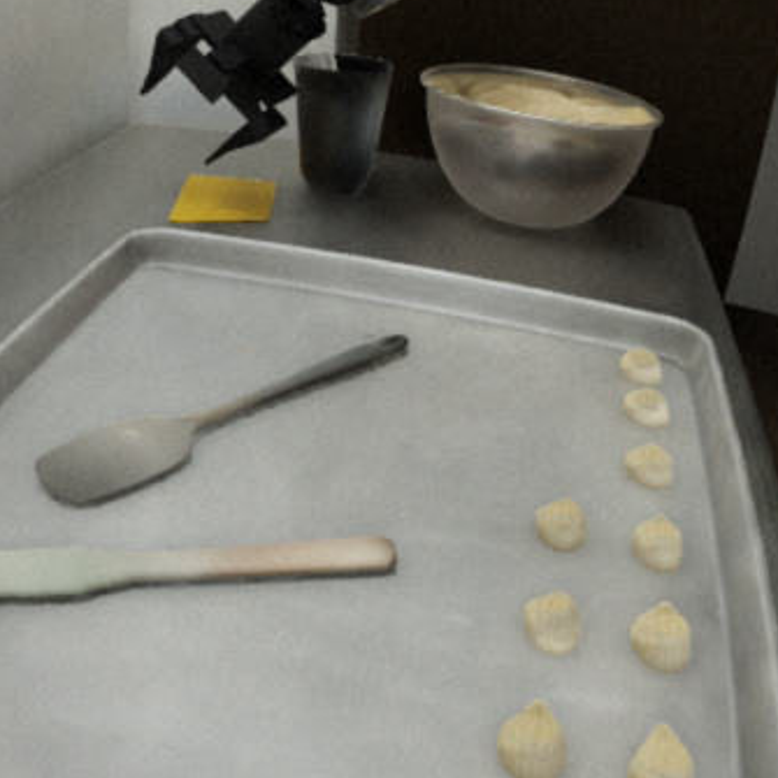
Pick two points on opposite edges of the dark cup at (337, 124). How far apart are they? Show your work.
Physical size ≈ 7.9 cm
Opposite edges: (297, 124), (380, 124)
Size in pixels = 380 − 297 = 83 px
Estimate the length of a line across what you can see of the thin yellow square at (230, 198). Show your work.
Physical size ≈ 8.9 cm
Opposite edges: (179, 198), (273, 198)
Size in pixels = 273 − 179 = 94 px
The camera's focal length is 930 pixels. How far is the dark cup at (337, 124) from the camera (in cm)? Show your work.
Distance = focal length × physical size ÷ size in pixels = 930 × 7.9 ÷ 83 = 88.5 cm
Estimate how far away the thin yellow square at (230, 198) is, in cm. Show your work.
Distance = focal length × physical size ÷ size in pixels = 930 × 8.9 ÷ 94 = 88.1 cm
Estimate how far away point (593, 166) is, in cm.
75.2
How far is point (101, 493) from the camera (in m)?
0.47
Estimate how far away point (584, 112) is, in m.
0.77
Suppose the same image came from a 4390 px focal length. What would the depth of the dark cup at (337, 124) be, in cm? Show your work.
Distance = focal length × physical size ÷ size in pixels = 4390 × 7.9 ÷ 83 = 417.8 cm
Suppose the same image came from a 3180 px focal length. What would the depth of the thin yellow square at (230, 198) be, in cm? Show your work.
Distance = focal length × physical size ÷ size in pixels = 3180 × 8.9 ÷ 94 = 301.1 cm
